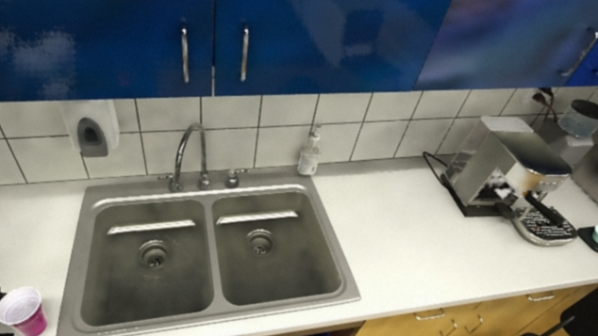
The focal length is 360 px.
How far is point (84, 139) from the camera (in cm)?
106.8
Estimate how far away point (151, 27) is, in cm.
62.9
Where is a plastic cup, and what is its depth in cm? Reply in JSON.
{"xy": [23, 300], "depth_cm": 90.0}
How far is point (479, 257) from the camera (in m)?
1.211
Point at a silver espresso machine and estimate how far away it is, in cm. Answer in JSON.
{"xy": [536, 164], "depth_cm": 111.1}
